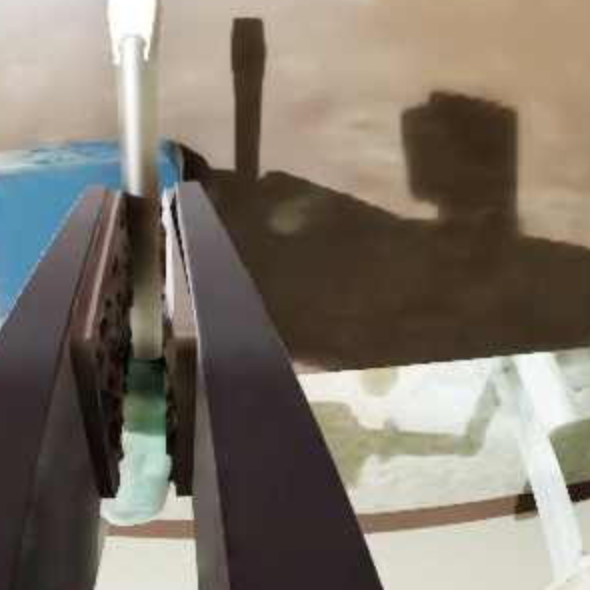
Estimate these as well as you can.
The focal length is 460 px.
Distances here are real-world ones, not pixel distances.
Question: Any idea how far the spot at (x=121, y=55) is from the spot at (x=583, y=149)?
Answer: 125 millimetres

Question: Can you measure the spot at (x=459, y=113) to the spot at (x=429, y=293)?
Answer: 57 millimetres

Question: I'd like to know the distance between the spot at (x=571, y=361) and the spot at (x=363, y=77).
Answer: 1603 millimetres

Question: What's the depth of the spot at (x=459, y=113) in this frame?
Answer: 109 millimetres

